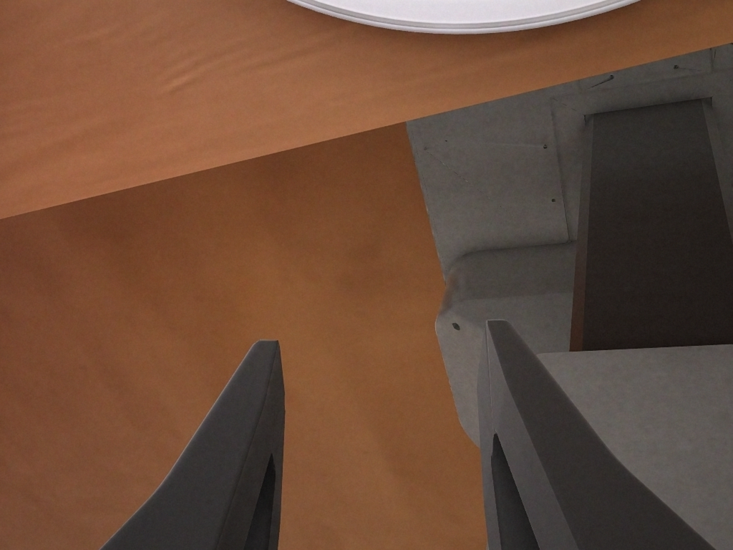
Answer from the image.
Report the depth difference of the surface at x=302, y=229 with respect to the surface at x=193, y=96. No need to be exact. about 104 cm
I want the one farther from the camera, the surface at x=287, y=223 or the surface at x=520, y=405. the surface at x=287, y=223
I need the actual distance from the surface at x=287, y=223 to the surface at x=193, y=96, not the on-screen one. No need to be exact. about 104 cm
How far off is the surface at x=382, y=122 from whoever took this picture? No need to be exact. about 27 cm
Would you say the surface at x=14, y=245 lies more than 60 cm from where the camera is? yep
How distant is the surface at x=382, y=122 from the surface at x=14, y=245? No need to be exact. about 138 cm
